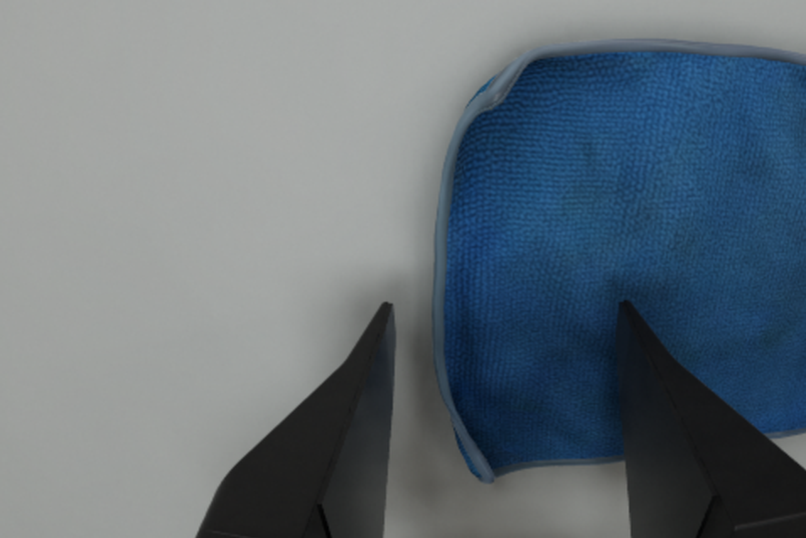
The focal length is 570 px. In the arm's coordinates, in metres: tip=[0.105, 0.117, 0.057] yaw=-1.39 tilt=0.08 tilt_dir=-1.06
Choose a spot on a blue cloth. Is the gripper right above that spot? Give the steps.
Blue cloth: at (793, 198)
Spot straight below the gripper: (498, 283)
Error right in the picture ≈ 0.097 m
Error up in the picture ≈ 0.026 m
Picture right, in the arm's axes = (cos(yaw), sin(yaw)) = (cos(-1.39), sin(-1.39)) = (0.180, -0.984)
Picture up, in the arm's axes = (-sin(yaw), cos(yaw)) = (0.984, 0.180)
Move = error right × picture right + error up × picture up = 0.097 × (0.180, -0.984) + 0.026 × (0.984, 0.180) = (0.043, -0.091) m
Target = tip + move = (0.105, 0.117) + (0.043, -0.091) = (0.148, 0.026) m
Distance to move = √(0.043² + (-0.091)²) = 0.101 m
Lined up (within 0.02 m)? 0.101 ≥ 0.02, so no
